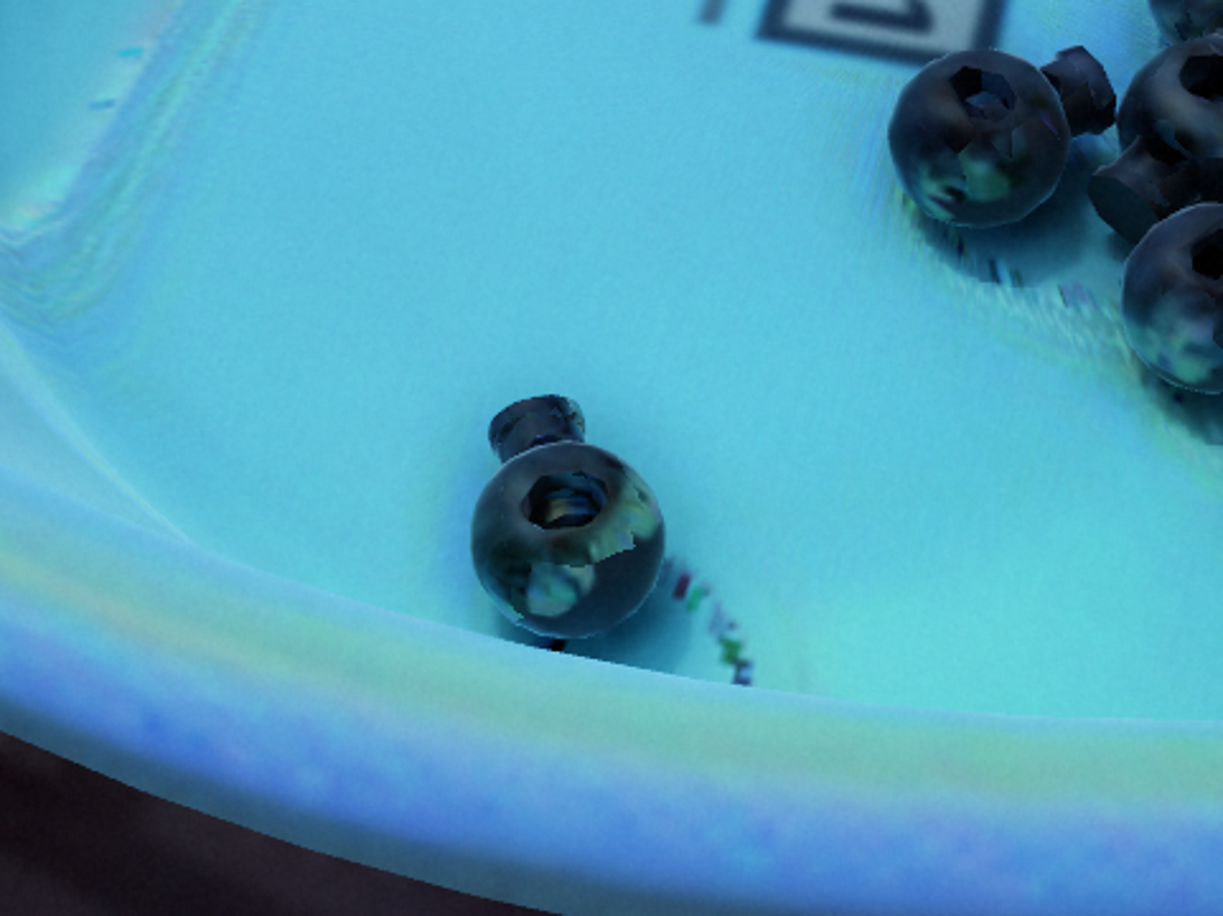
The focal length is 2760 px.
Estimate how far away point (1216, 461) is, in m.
0.263
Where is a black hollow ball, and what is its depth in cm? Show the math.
Position in the image: (542, 451)
Edges: (500, 465), (633, 613)
Size in pixels = sqrt((633 - 500)^2 + (613 - 465)^2) = 199 px
Real size: about 1.8 cm
Distance from the camera = focal length * real size / size in pixels = 2760 * 1.8 / 199 = 25.0 cm
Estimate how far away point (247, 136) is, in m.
0.297
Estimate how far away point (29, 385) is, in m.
0.258
